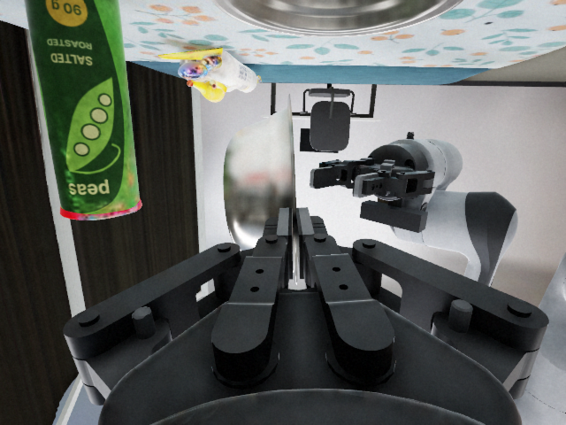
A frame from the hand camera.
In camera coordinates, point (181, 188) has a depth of 1226 mm.
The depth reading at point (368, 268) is 110 mm.
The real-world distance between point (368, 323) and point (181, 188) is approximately 1248 mm.
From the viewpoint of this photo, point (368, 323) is 64 mm away.
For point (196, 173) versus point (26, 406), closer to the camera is point (26, 406).
